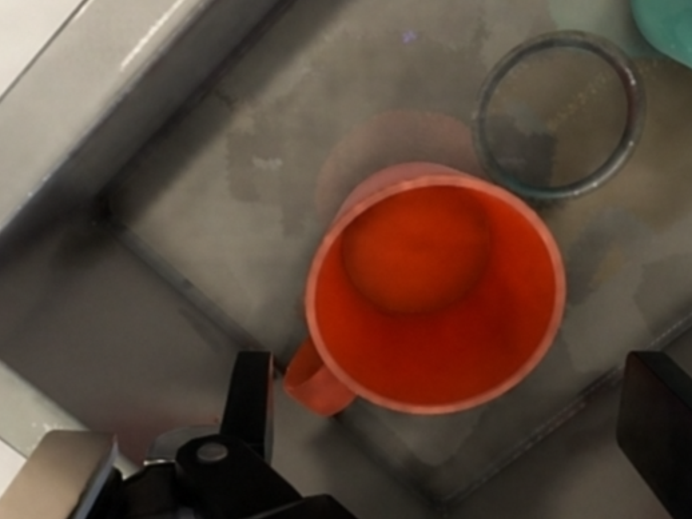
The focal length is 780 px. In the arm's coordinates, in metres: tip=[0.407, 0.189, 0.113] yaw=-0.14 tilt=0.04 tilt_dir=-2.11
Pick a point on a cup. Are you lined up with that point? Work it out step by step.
Cup: at (385, 323)
Where the gripper would land: (412, 280)
Error right in the picture: about -0.008 m
Error up in the picture: about -0.010 m
Picture right, in the arm's axes = (cos(yaw), sin(yaw)) = (cos(-0.14), sin(-0.14)) = (0.990, -0.140)
Picture up, in the arm's axes = (-sin(yaw), cos(yaw)) = (0.140, 0.990)
Move = error right * picture right + error up * picture up = -0.008 * (0.990, -0.140) + (-0.010) * (0.140, 0.990) = (-0.009, -0.009) m
Goal = tip + move = (0.407, 0.189) + (-0.009, -0.009) = (0.398, 0.180) m
Distance to move = sqrt((-0.009)^2 + (-0.009)^2) = 0.013 m
Lined up (within 0.02 m)? 0.013 < 0.02, so yes
